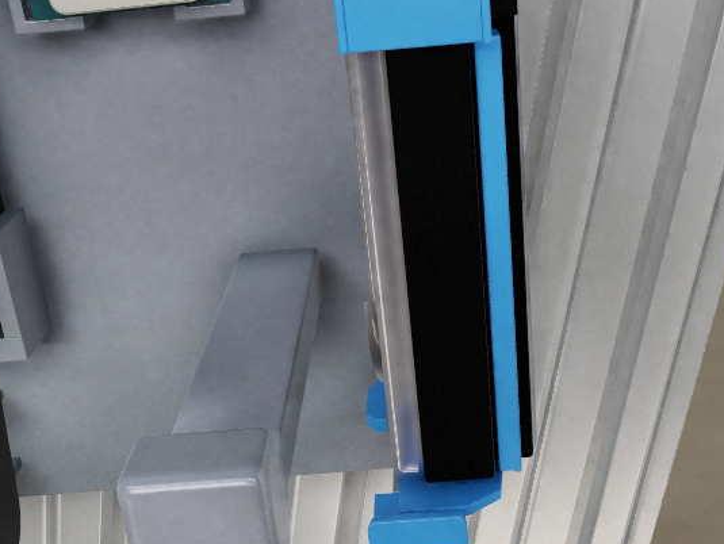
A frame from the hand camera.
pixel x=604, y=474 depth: 0.361 meters
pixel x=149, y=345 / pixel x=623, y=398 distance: 0.154 meters
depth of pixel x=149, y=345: 0.338 meters
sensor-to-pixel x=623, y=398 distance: 0.350 meters
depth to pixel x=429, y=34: 0.146 meters
